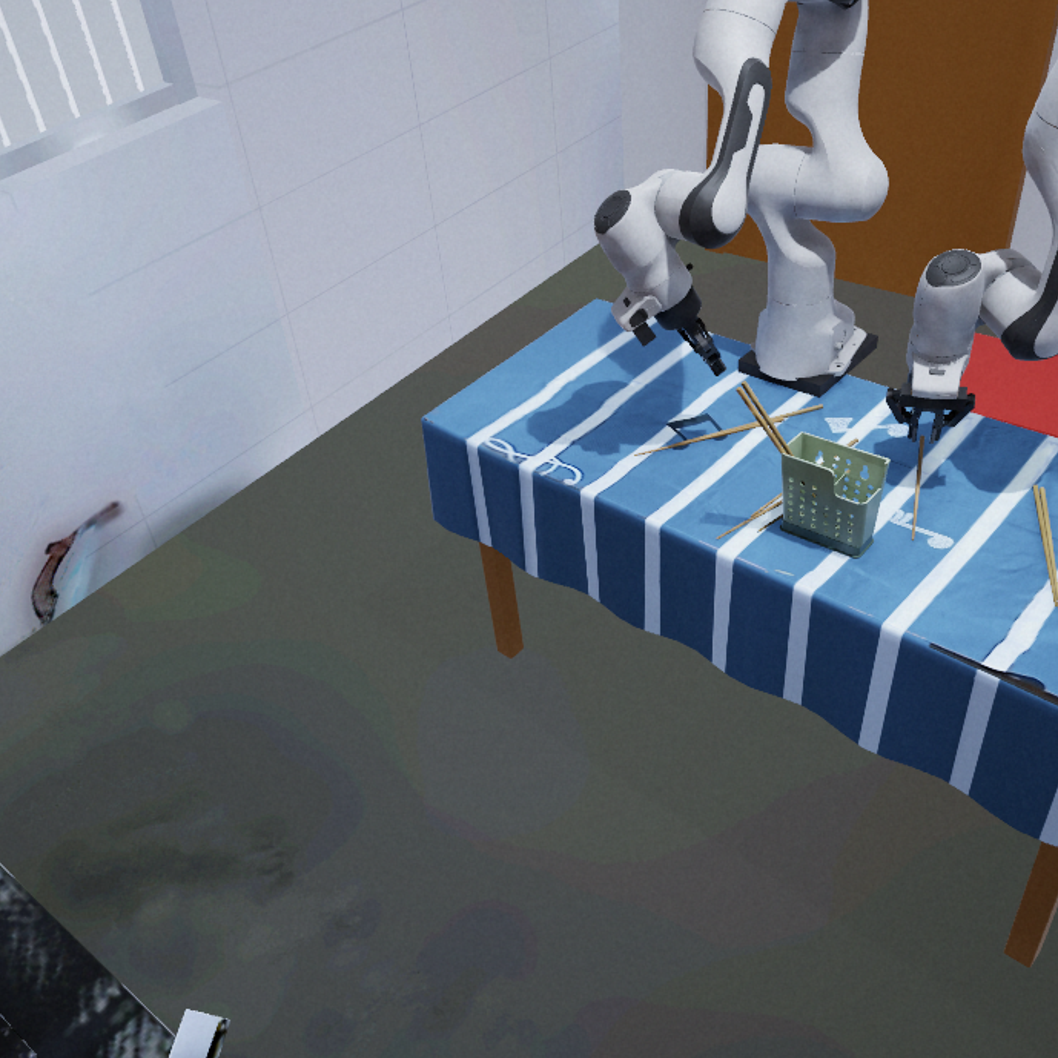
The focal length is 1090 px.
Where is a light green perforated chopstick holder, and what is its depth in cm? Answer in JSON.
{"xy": [805, 469], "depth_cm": 156.7}
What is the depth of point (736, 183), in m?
1.535
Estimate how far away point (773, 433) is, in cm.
156.8
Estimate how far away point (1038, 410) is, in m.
2.165
